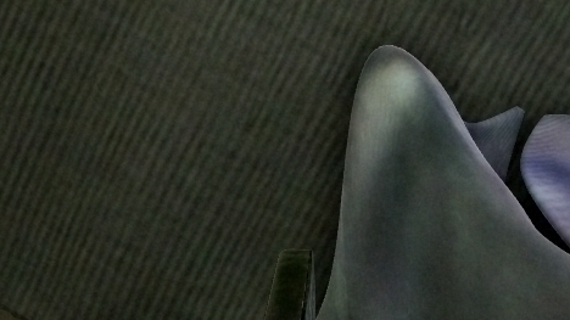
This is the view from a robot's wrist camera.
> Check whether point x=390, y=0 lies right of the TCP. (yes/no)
No
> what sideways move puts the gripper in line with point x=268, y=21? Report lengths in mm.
Left by 58 millimeters
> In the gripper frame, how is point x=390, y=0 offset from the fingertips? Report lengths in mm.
Left by 26 millimeters, up by 56 millimeters, forward by 38 millimeters
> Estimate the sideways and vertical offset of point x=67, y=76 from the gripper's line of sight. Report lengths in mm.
Left by 113 millimeters, up by 36 millimeters
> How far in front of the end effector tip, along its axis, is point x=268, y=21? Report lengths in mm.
Approximately 37 millimeters
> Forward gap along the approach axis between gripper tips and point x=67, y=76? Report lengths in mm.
Approximately 36 millimeters
